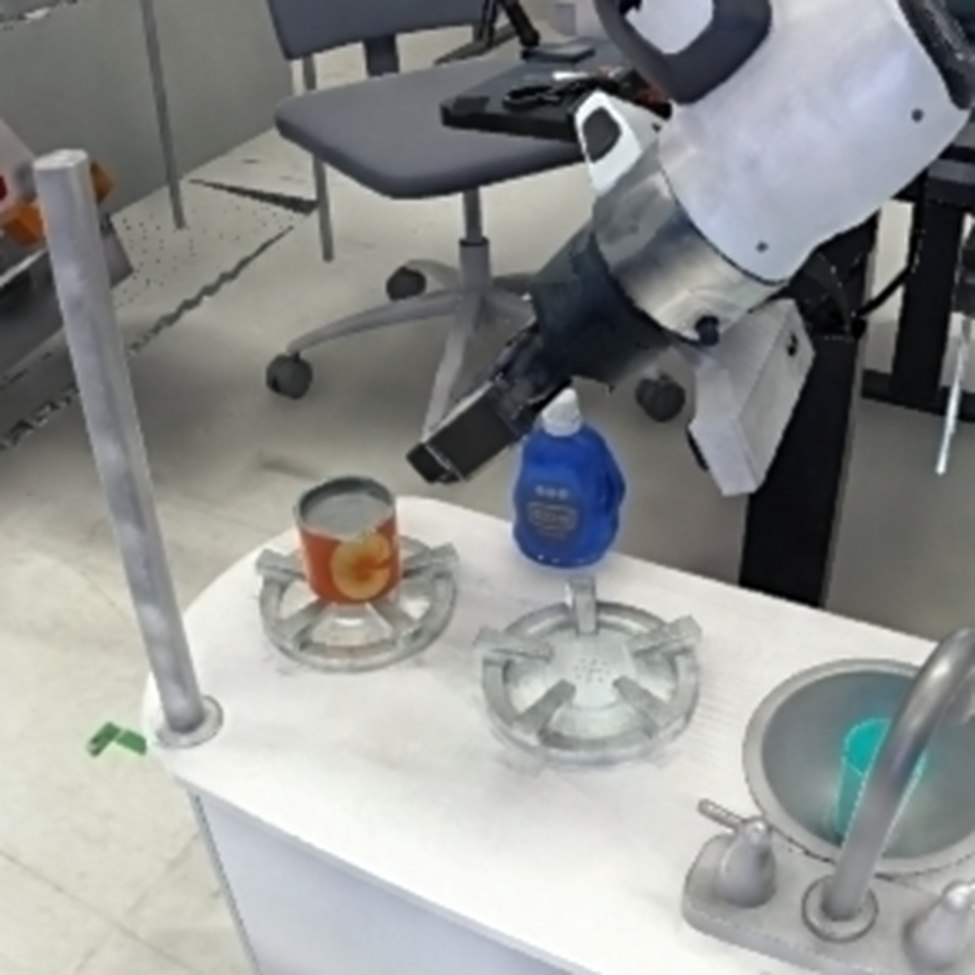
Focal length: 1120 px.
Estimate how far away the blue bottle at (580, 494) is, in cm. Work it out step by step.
True size ≈ 7.4 cm
Edges: (513, 494), (625, 494)
Size in the image = 625 - 513 = 112 px
Depth = focal length × true size / size in the image = 1120 × 7.4 / 112 = 74.0 cm
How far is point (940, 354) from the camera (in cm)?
160.3
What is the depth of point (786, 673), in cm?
64.5
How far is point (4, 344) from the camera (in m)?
1.60
